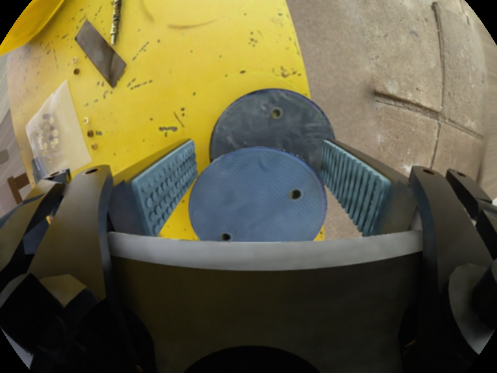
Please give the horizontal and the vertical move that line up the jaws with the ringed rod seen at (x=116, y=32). Move 10.4 centimeters left and 9.7 centimeters up.
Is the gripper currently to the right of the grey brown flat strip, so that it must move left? yes
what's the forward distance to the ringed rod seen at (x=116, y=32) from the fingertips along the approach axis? About 1.3 centimeters along the axis.
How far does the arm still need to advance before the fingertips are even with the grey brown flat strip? Estimated 1.6 centimeters.
